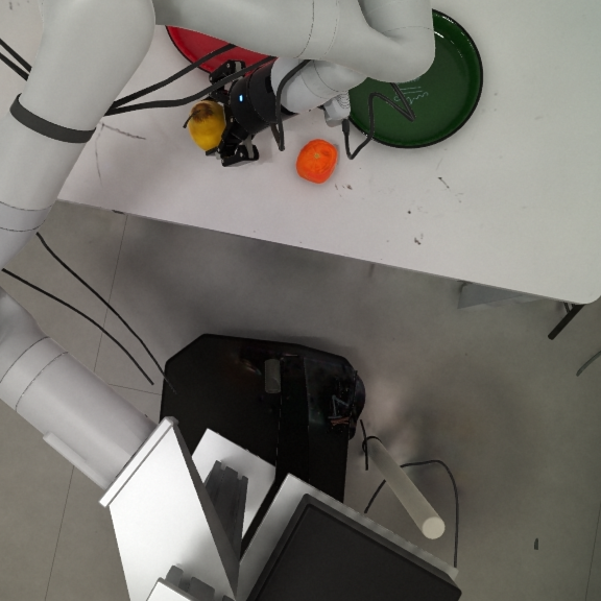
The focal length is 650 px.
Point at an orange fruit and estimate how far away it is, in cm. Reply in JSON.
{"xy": [318, 157], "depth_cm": 98.0}
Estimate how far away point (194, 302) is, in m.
1.60
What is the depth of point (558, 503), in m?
1.53
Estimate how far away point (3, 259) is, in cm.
68.2
